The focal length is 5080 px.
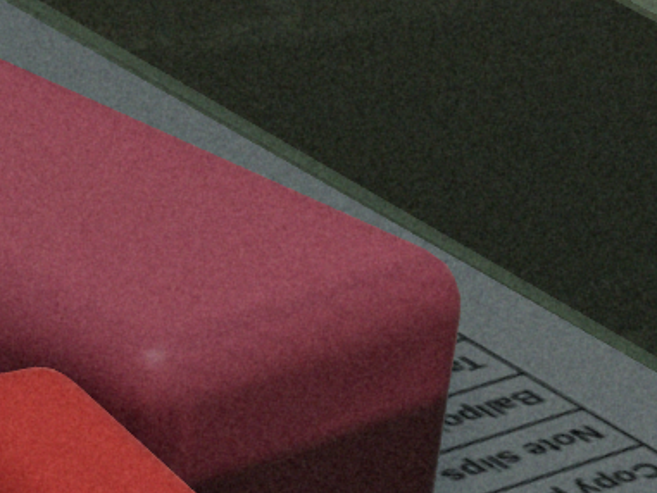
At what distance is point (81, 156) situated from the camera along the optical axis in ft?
2.103

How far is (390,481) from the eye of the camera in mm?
629

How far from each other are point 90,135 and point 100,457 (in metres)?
0.083

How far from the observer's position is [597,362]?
2.304ft

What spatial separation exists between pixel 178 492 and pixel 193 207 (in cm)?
7.1

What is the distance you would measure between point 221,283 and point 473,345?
0.098 metres

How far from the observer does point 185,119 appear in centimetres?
76.4

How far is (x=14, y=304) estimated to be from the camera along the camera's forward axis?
607 millimetres

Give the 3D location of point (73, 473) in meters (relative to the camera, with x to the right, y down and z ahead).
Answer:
(-0.029, 0.025, 0.569)

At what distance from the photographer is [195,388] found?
1.961ft

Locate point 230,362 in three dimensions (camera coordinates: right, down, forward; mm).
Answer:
(-12, 14, 601)

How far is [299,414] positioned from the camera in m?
0.612

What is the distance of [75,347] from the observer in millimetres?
601

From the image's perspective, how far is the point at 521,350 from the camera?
70.3 cm

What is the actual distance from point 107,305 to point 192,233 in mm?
24

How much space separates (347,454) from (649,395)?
3.32 inches

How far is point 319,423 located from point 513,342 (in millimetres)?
95

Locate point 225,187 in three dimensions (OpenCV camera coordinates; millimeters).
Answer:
(-13, -7, 637)
